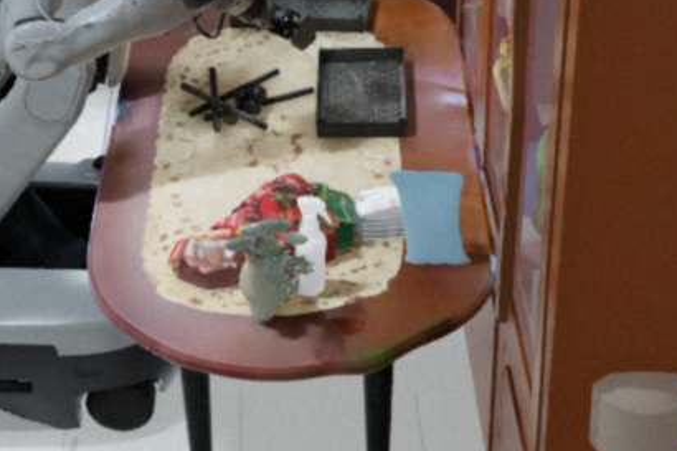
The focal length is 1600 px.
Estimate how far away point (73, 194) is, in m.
3.48
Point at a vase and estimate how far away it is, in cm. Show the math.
Location: (263, 251)
Endpoints: (239, 279), (301, 256)
Apparent size = √((301 − 239)² + (279 − 256)²) = 66 px
Physical size ≈ 10.7 cm
Distance = focal length × physical size ÷ apparent size = 1600 × 10.7 ÷ 66 = 259.4 cm
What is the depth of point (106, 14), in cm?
265.2
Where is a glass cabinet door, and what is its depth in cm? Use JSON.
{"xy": [537, 152], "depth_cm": 233.6}
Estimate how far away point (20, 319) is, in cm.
314.0
